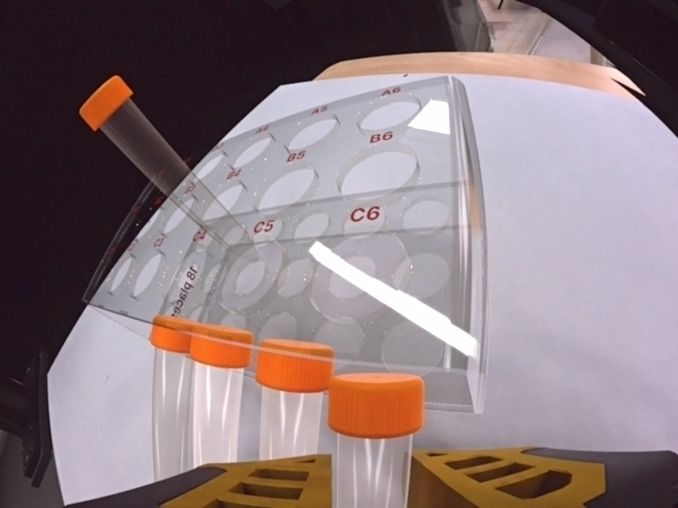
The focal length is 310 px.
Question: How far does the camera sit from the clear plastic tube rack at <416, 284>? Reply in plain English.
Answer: The camera is 4.2 centimeters from the clear plastic tube rack at <416, 284>.

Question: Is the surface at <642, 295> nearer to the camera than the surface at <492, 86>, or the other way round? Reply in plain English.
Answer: Pretty sure it's the surface at <642, 295>.

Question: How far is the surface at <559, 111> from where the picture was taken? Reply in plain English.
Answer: The depth is 13.9 centimeters.

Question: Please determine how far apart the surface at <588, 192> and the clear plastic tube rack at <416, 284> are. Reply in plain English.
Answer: Roughly 12.9 centimeters.

